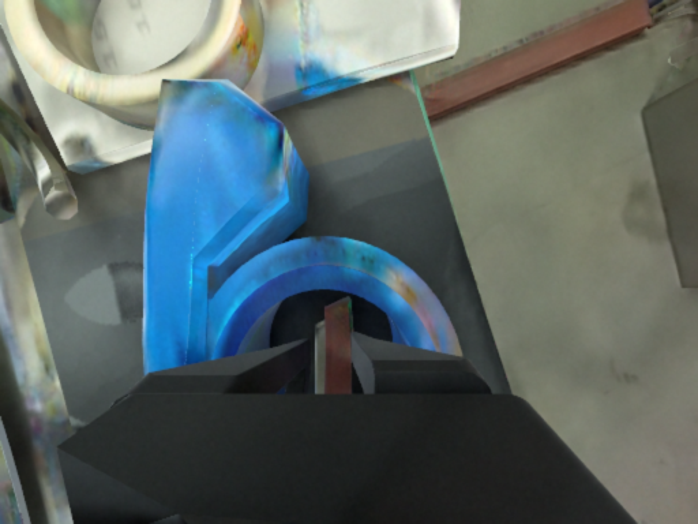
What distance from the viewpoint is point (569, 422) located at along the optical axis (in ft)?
3.013

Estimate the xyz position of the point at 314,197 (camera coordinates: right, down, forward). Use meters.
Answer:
(-0.018, -0.034, 0.150)

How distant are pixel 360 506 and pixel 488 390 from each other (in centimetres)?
2.8

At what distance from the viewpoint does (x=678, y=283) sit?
0.926 m

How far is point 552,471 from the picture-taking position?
0.033 meters

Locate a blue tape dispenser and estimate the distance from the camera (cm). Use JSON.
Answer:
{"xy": [228, 168], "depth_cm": 9.6}

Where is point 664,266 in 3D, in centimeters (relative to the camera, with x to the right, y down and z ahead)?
(102.5, 1.5, 92.7)

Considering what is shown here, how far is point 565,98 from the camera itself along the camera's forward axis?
93.3 cm

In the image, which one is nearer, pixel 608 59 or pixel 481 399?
pixel 481 399

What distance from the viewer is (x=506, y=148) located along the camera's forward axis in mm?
930

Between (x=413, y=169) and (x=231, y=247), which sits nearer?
(x=231, y=247)

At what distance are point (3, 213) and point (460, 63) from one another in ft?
3.742

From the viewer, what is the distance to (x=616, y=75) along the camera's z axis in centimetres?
93.5

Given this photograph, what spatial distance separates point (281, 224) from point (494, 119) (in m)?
1.047

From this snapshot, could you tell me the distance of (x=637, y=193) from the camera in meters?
0.930

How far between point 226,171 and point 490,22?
1.236 meters

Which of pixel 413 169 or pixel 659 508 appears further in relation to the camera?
pixel 659 508

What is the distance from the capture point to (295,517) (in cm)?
3.1
